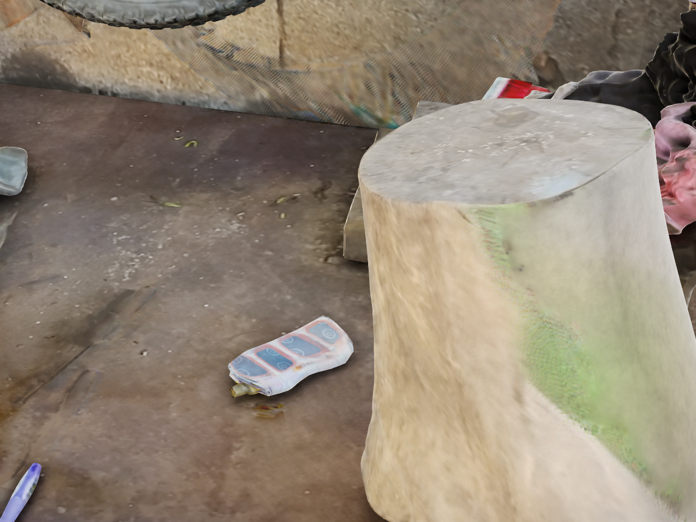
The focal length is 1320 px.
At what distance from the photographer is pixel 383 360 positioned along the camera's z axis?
896 millimetres

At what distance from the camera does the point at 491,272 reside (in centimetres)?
79.8

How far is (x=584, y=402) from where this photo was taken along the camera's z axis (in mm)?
820

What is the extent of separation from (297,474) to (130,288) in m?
0.301

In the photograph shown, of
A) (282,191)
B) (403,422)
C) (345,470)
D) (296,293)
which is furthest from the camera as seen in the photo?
(282,191)

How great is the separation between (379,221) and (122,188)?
646mm

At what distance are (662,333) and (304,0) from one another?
802mm

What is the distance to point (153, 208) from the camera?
4.558 ft

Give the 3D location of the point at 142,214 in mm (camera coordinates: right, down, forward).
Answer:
(-215, -49, 1380)

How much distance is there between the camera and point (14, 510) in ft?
3.369

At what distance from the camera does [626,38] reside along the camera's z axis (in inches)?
57.47

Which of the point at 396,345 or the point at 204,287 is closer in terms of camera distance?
the point at 396,345

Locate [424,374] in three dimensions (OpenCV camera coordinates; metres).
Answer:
(0.050, 0.074, 0.857)

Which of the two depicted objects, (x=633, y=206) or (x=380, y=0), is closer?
(x=633, y=206)

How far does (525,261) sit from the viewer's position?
792 mm

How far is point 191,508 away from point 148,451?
7.6 centimetres

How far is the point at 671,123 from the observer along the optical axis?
1.092 meters
